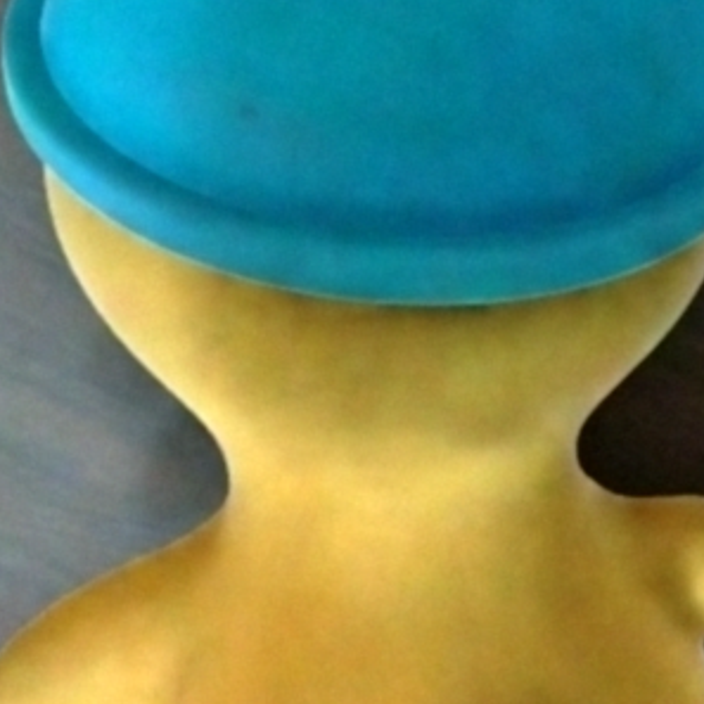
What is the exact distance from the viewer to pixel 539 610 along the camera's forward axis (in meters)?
0.11

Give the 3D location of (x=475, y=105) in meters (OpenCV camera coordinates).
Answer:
(0.007, -0.014, 0.086)

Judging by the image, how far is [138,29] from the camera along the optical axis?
92 millimetres

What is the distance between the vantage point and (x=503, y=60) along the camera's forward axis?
0.284ft

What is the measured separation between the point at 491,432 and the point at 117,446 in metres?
0.06

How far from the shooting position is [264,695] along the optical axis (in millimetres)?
112

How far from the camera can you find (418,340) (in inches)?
3.76

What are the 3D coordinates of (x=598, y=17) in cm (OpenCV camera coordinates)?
(1.4, -2.0, 8.9)

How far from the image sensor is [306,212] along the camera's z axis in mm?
88

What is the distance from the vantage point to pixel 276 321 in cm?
9.6

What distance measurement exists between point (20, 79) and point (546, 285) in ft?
0.12

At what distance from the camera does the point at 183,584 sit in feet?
0.40

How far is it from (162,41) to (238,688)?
0.160 ft

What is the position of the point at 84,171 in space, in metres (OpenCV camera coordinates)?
(-0.016, -0.011, 0.092)

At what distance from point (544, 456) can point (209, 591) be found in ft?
0.09

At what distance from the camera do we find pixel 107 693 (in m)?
0.12
